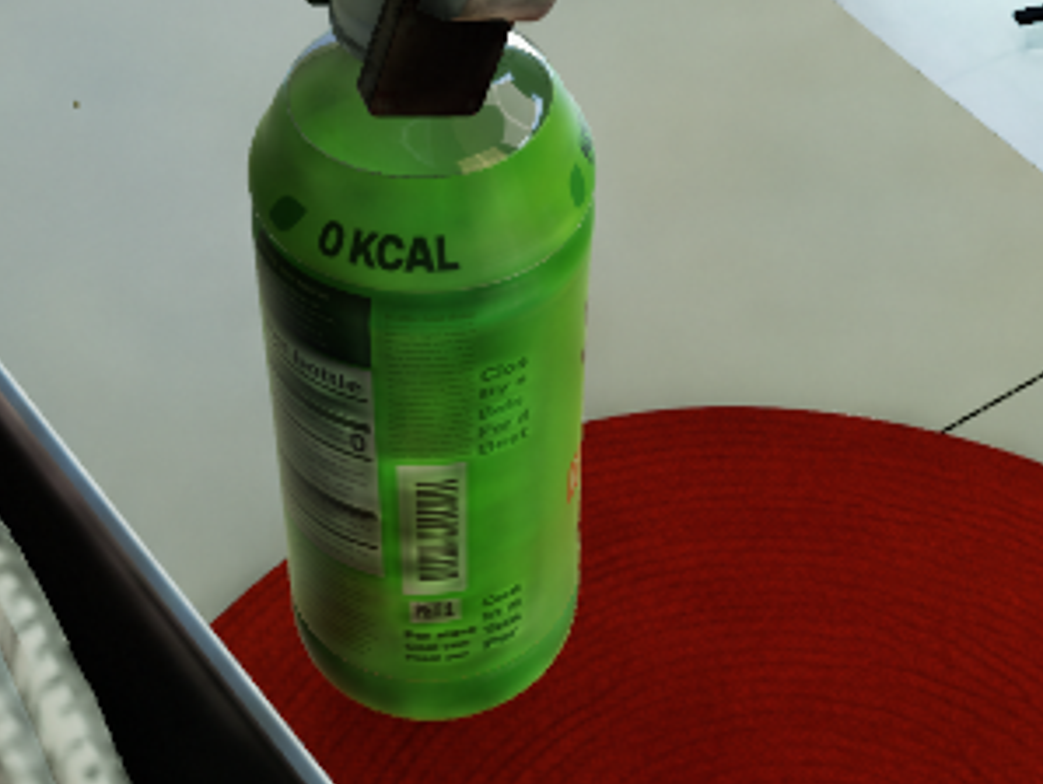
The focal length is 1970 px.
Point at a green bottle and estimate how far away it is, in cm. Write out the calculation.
Location: (481, 309)
Edges: (266, 357), (584, 357)
Span in the image = 584 - 266 = 318 px
True span ≈ 6.3 cm
Distance from the camera = focal length * true span / span in the image = 1970 * 6.3 / 318 = 39.0 cm
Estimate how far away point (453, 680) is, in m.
0.440
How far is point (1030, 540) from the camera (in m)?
0.563
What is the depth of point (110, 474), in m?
0.559
